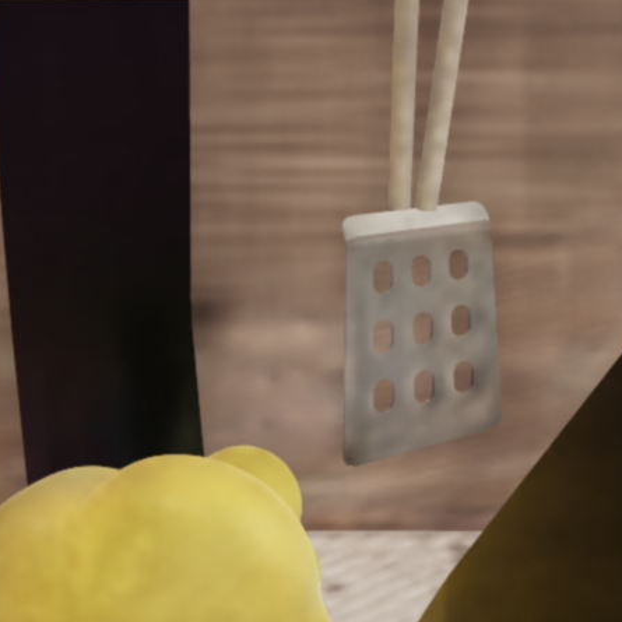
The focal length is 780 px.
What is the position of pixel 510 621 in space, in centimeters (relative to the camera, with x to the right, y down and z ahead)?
(1.6, 2.5, 6.3)

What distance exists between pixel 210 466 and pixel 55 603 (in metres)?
0.025

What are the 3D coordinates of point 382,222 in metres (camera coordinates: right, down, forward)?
(0.012, -0.015, 0.134)

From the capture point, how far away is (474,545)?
0.071 metres

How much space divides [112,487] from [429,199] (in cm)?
7.4

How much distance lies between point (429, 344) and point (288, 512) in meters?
0.050

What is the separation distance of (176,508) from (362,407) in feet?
0.170

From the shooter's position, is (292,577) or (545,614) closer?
(545,614)

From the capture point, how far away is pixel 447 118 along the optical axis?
131mm

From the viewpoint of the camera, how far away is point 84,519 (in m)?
0.090

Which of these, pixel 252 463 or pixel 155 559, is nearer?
pixel 155 559

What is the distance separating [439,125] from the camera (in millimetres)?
131

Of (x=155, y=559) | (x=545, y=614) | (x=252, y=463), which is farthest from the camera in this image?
(x=252, y=463)

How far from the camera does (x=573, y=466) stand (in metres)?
0.053

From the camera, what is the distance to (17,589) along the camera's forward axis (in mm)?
89

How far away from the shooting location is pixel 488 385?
139 millimetres

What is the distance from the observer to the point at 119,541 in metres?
0.086

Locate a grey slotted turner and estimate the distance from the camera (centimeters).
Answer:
(393, 432), 13.4 centimeters
